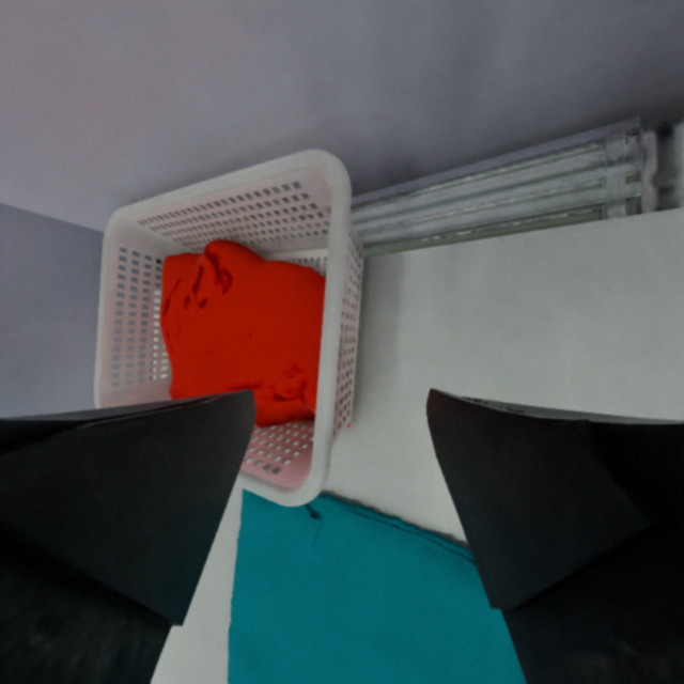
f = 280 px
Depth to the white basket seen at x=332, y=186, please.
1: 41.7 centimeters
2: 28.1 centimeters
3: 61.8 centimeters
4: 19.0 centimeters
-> 4
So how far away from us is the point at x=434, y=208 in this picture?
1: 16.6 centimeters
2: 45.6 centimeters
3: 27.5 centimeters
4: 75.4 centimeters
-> 3
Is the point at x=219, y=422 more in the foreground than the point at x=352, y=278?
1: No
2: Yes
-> 2
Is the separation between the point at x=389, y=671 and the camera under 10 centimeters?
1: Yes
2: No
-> 2
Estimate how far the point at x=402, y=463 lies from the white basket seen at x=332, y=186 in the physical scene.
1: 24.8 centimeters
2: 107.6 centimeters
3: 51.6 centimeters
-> 1
